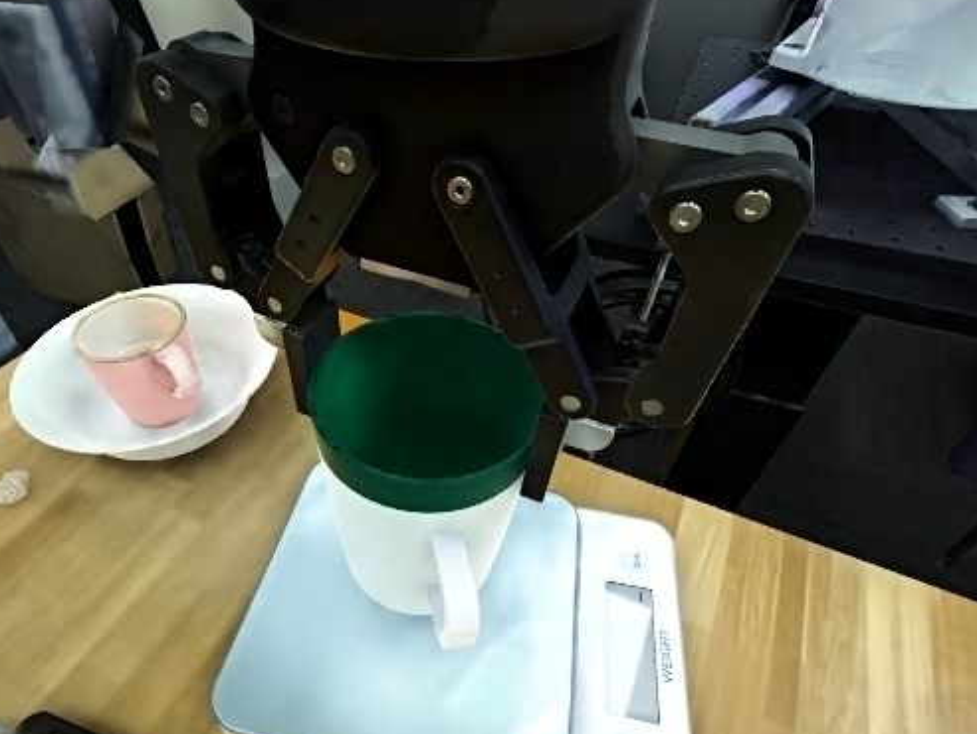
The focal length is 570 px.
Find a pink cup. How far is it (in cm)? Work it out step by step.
Pixel: (137, 379)
Opposite edges: (108, 301), (190, 414)
Size in pixels = √((190 - 108)² + (414 - 301)²) = 140 px
True size ≈ 8.5 cm
Distance from the camera = focal length × true size / size in pixels = 570 × 8.5 / 140 = 34.6 cm
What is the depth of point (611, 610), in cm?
27.0
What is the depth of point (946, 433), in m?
1.321
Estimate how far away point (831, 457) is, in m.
1.279
